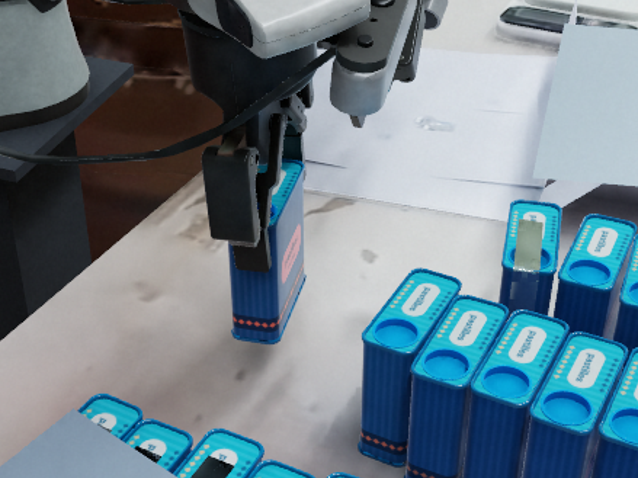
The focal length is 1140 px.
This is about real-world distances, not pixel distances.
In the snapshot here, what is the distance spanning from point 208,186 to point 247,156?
31mm

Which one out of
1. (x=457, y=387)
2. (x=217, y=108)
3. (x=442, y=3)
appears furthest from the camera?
(x=217, y=108)

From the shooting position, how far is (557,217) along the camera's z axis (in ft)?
2.555

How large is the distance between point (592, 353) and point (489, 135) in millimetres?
417

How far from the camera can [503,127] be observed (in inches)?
41.79

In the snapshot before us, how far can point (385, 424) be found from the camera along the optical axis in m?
0.696

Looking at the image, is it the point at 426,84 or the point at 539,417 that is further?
the point at 426,84

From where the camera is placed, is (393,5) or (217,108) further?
(217,108)

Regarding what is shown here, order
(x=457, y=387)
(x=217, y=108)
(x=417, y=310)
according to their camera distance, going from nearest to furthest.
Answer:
(x=457, y=387)
(x=417, y=310)
(x=217, y=108)

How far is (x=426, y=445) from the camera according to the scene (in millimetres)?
670

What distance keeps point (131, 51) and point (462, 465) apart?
3.708 feet

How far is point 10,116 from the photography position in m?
1.049

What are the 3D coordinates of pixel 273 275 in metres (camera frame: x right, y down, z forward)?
(-0.028, 0.023, 0.719)

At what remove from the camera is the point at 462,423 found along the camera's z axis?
657 mm

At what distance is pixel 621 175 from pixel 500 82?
30.3 centimetres

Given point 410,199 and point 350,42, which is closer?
point 350,42

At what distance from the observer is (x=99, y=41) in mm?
1679

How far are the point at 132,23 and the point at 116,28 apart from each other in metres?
0.027

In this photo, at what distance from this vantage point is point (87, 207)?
187.2 centimetres

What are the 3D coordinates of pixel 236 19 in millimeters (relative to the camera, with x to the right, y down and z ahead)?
(-41, -108, 566)

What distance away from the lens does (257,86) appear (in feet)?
2.074

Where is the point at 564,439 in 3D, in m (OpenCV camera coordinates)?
(0.130, 0.106, 0.616)

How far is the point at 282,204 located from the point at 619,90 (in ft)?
1.238
